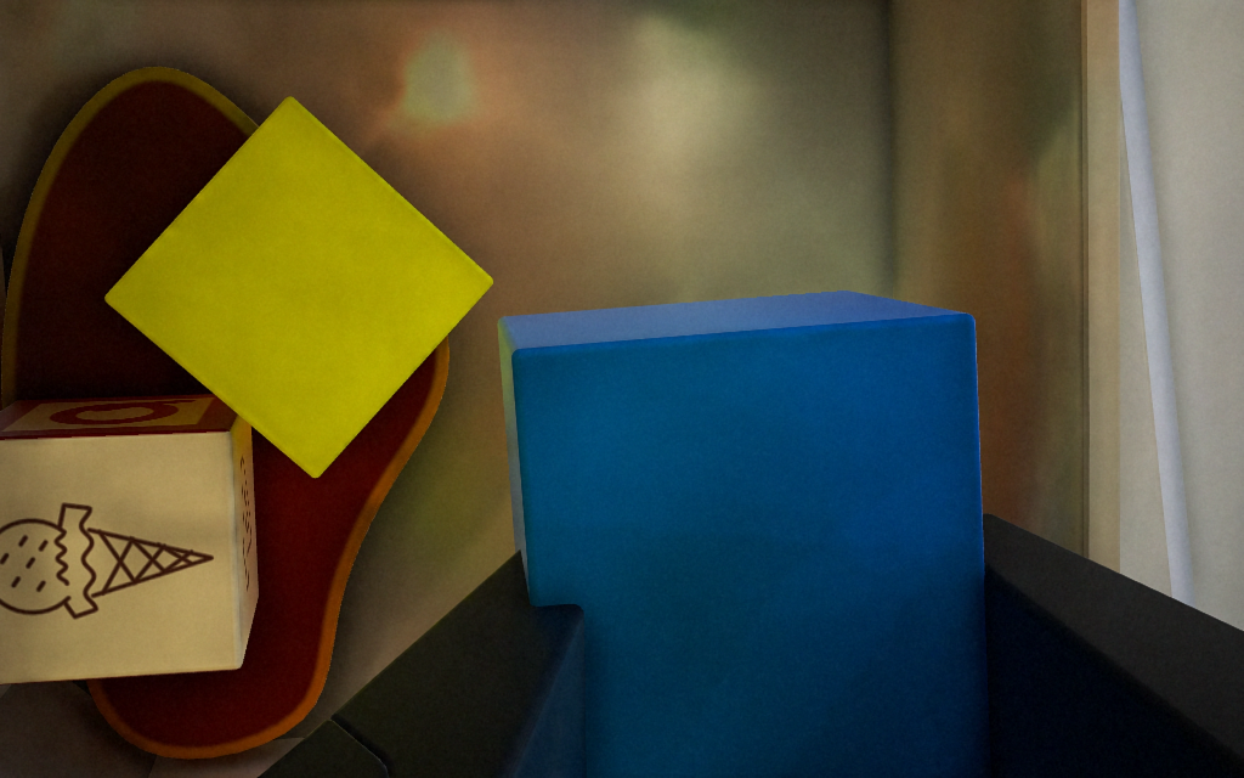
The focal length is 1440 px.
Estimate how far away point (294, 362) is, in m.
0.154
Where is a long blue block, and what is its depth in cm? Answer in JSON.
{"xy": [741, 488], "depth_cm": 8.9}
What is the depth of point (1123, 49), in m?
0.190
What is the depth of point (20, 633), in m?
0.155
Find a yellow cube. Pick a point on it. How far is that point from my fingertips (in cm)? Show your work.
Where the fingertips would meet: at (743, 592), depth ≈ 10.9 cm
Yellow cube: at (346, 310), depth ≈ 15.4 cm
Ahead = object depth - fingertip depth = 15.4 - 10.9 = 4.5 cm
Right of the fingertips ≈ -3.9 cm
Down from the fingertips ≈ -2.4 cm
Straight-line distance = √(ahead² + right² + down²) = √(4.5² + (-3.9)² + (-2.4)²) = 6.4 cm
